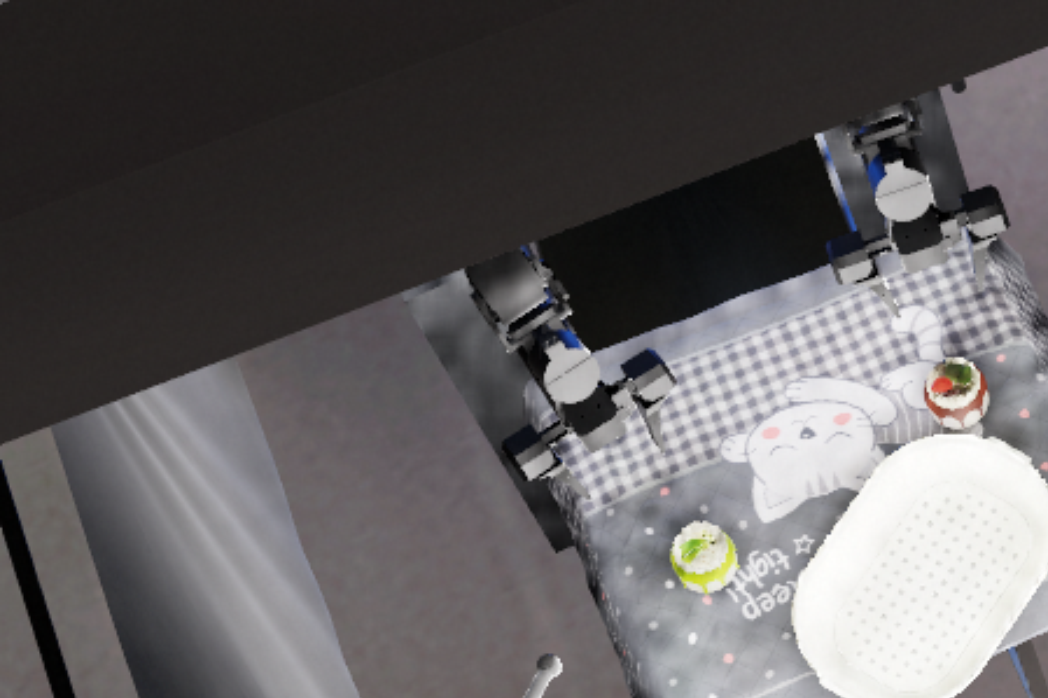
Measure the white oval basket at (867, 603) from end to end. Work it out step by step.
Real span ≈ 31.9 cm
Opposite edges: (841, 695), (1010, 447)
Apparent span = √((1010 - 841)² + (695 - 447)²) = 300 px
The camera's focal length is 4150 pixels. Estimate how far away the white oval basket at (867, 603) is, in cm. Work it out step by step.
Depth = focal length · real span / apparent span = 4150 · 31.9 / 300 = 441.3 cm
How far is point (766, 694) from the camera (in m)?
4.351
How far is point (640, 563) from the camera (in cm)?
442.4
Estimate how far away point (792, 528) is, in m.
4.417
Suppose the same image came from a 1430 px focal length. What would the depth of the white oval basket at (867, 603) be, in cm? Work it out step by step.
Depth = focal length · real span / apparent span = 1430 · 31.9 / 300 = 152.1 cm
